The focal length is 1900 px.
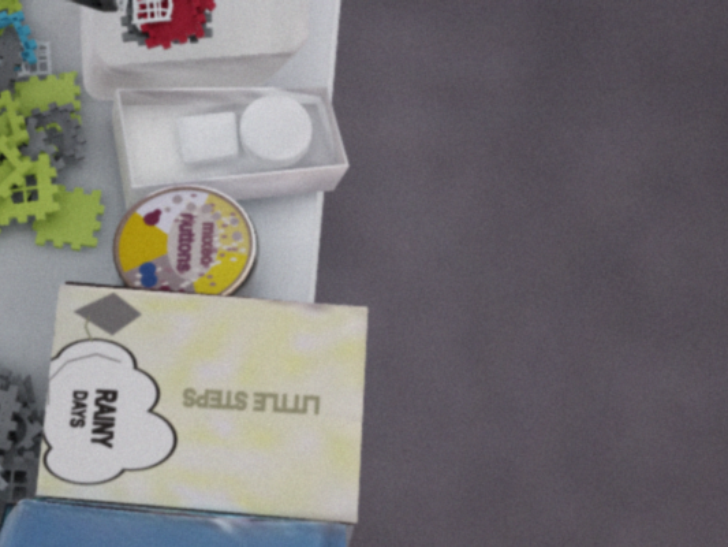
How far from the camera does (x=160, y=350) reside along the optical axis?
1.386 meters

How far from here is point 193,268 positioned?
145.8 centimetres

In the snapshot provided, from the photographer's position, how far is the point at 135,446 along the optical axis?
1357 mm

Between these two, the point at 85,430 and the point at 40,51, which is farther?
the point at 40,51

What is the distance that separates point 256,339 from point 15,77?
1.082ft

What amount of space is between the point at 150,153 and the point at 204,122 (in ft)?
0.162

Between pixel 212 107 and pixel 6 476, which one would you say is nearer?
pixel 6 476

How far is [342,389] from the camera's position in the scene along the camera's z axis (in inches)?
54.42

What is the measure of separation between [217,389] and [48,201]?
23.8 centimetres

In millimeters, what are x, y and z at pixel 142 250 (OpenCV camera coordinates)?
(-170, -17, 1466)

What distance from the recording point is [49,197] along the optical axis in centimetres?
150.6

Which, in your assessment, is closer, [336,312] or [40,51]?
[336,312]

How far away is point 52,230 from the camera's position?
1.515 metres

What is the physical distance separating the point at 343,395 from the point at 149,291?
0.163m

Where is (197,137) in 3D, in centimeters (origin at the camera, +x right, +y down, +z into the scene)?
(-13.3, -10.9, 152.0)

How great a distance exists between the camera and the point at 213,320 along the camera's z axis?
55.00 inches

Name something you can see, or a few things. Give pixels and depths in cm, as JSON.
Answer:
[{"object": "yellow shoebox", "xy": [297, 398], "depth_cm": 137.8}, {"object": "white small block", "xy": [216, 142], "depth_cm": 151.9}]

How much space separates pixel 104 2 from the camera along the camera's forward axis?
1.465 meters
